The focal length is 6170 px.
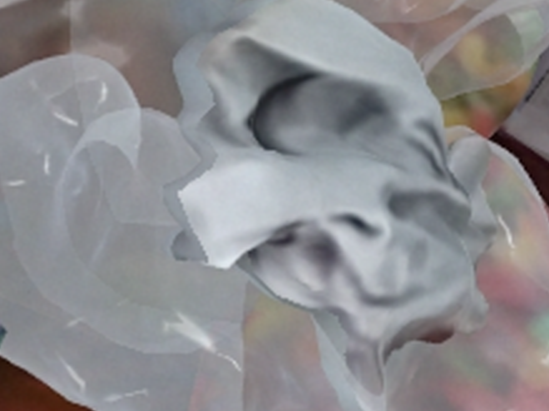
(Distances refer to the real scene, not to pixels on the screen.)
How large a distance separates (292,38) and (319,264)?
2.95 inches

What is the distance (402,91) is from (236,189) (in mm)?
78

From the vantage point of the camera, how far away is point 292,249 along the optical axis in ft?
6.624

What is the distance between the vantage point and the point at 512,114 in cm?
217.0

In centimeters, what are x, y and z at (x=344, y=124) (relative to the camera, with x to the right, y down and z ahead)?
(2.3, -2.7, 204.7)

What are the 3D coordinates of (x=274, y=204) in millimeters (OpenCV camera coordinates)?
(0, 0, 2001)

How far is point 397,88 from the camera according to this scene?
2042mm

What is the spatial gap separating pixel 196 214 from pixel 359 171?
0.195ft

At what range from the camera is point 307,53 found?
6.652ft

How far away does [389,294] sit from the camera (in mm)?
2038

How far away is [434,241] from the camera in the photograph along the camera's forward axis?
6.712 feet

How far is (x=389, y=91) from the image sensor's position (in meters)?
2.042

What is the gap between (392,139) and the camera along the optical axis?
6.720 ft
